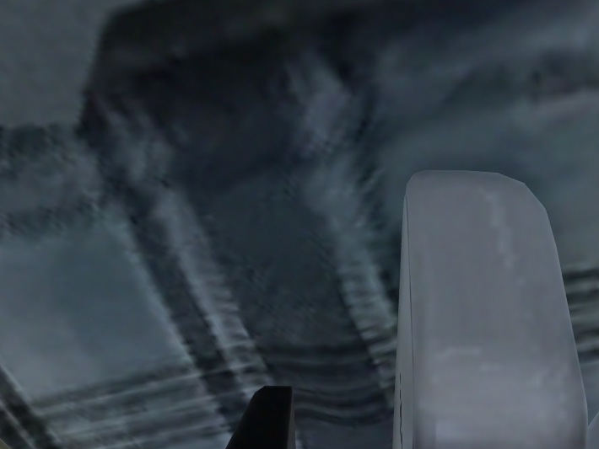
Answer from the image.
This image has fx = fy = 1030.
**How much distance separates the camera from the surface at [485, 309], in centimeters? No need to be exact.**
About 9cm

**Which has the larger depth value, the surface at [551, 237] or the surface at [250, 441]?**
The surface at [551, 237]

**How far are the surface at [551, 237] and the surface at [505, 436] from each other, in centimeters? No need to be exact.**
About 3cm

**What is the distance between the camera and the surface at [517, 192], in centimeters? No need to be exact.**
About 10cm

